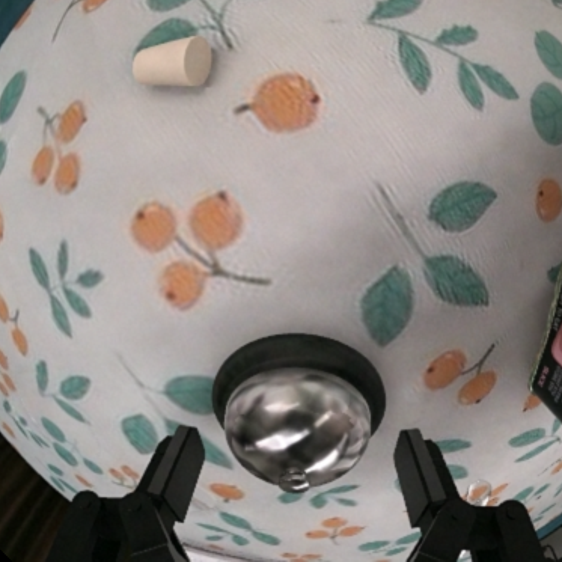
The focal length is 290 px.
How far ahead of the fingertips, along the approach axis, is the beige cork, in m? Number only.
0.007

How far ahead of the fingertips, along the approach axis, is the spot at (241, 303), in m? Number only.
0.023

How far ahead of the fingertips, along the approach axis, is the spot at (85, 482), in m? Number only.
0.022

